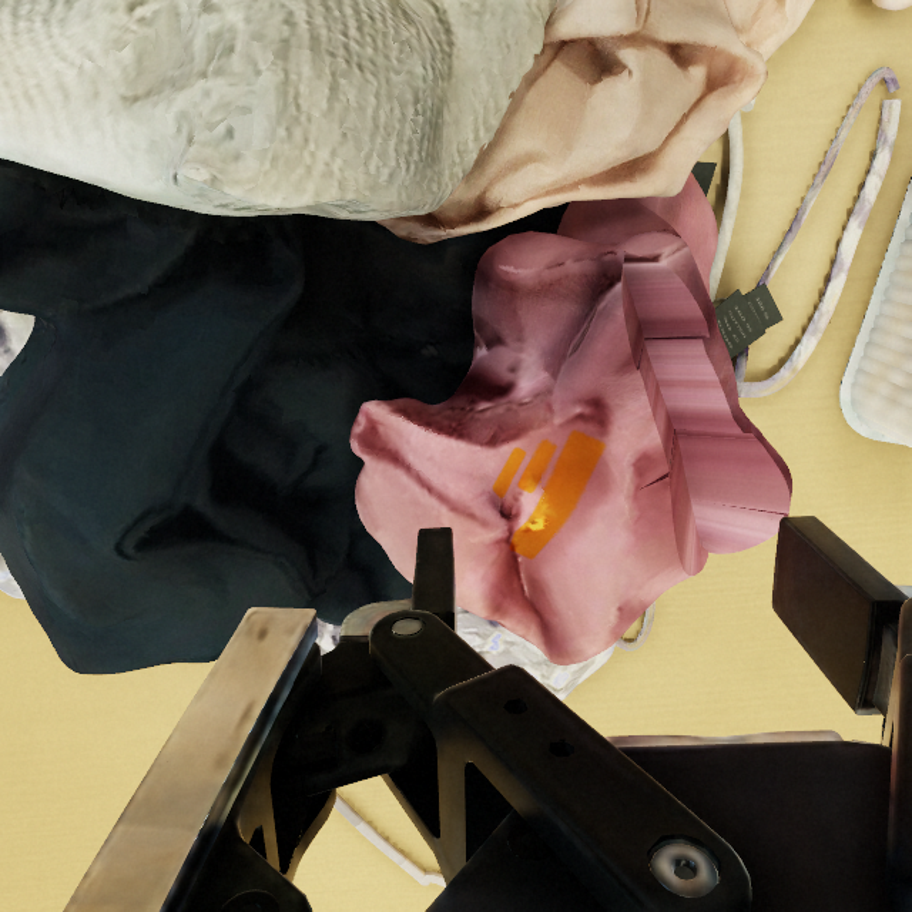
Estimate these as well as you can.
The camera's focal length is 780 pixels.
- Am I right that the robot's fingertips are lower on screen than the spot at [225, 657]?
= no
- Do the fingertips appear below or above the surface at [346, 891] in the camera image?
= above
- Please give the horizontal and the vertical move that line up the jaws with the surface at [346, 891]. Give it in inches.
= left 3.8 / down 12.5
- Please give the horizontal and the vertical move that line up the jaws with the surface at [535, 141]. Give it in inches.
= left 0.3 / up 3.5
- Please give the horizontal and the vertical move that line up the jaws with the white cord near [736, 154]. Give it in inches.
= right 3.2 / up 3.5
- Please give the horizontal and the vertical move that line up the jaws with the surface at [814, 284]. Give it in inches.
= right 5.0 / up 1.4
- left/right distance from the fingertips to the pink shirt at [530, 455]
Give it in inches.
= left 0.3
